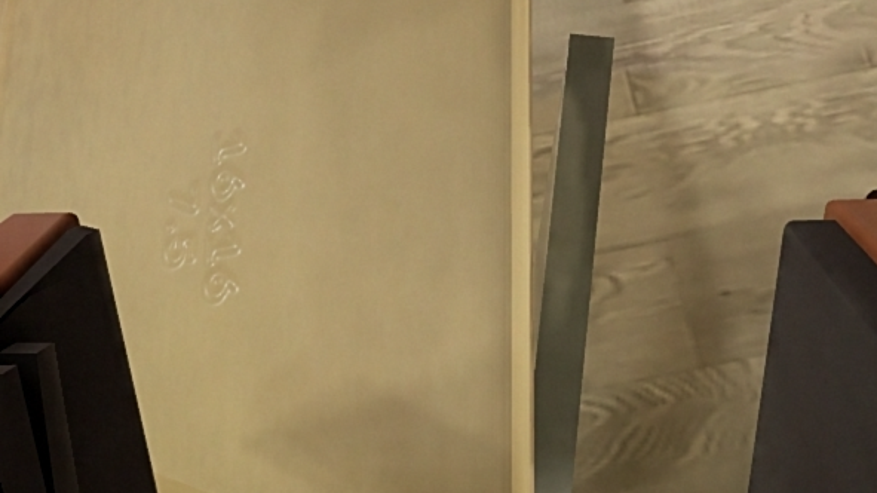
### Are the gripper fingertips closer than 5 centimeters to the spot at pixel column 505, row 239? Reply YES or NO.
NO

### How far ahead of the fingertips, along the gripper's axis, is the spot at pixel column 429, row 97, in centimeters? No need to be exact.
14 centimeters

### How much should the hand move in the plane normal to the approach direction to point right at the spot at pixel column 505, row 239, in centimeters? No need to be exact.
right 1 centimeter / down 3 centimeters

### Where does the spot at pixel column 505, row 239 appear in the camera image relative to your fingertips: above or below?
above

